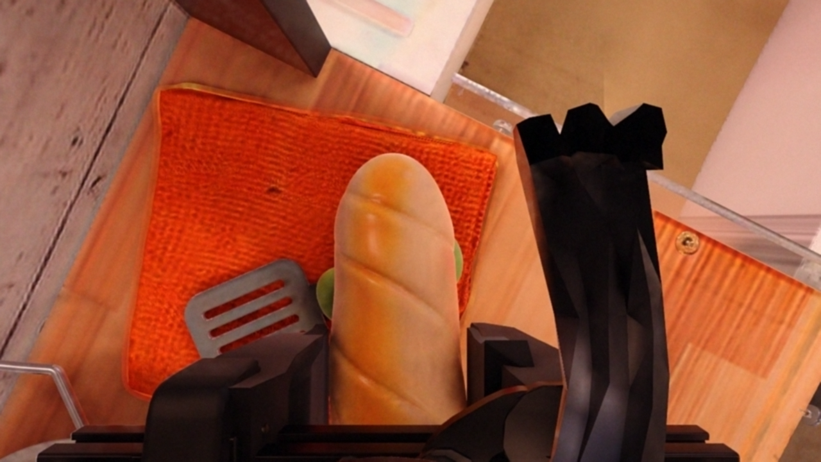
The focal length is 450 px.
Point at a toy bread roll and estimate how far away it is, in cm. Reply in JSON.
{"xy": [397, 238], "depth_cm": 10.0}
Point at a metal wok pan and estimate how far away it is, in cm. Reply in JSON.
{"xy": [42, 368], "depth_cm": 12.6}
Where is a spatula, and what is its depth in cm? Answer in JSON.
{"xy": [294, 288], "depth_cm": 14.6}
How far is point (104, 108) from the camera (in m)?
0.136
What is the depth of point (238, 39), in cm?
15.2
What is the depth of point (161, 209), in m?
0.149
